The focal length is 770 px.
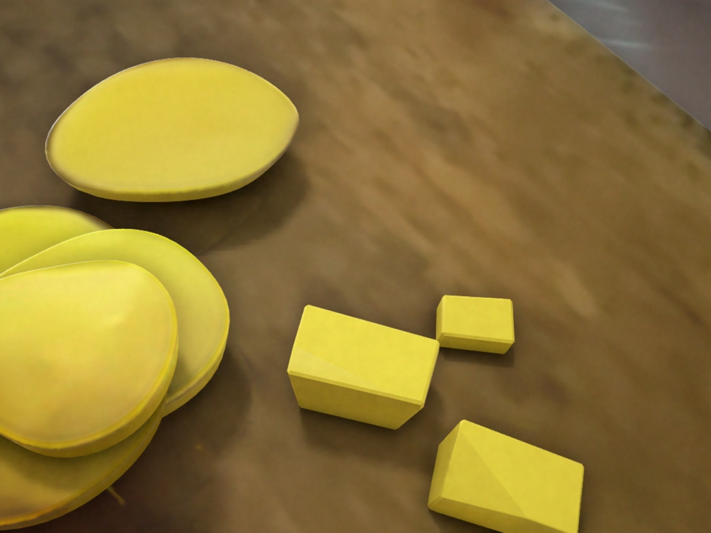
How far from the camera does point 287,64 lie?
22.1cm

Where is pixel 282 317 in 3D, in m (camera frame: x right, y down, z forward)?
(-0.017, 0.012, 0.182)

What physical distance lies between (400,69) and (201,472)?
0.13m

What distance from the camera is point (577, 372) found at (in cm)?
18.1

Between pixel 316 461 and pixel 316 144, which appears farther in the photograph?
pixel 316 144

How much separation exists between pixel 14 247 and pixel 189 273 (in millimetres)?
44

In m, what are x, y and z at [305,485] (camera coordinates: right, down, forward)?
(-0.011, 0.047, 0.164)

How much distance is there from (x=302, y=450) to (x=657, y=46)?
0.641ft

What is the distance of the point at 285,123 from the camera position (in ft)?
0.62

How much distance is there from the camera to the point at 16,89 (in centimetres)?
20.9

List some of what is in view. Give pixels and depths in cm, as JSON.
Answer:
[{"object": "yellow potato slice", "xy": [166, 102], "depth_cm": 19.0}, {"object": "potato chunk", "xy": [482, 490], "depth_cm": 15.0}]

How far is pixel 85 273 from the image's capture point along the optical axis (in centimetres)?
13.8

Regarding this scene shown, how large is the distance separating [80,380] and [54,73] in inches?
4.62

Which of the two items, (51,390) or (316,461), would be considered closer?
(51,390)

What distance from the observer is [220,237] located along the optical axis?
0.19 m

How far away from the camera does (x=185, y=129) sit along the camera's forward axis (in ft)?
0.61

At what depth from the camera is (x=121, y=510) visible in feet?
0.52
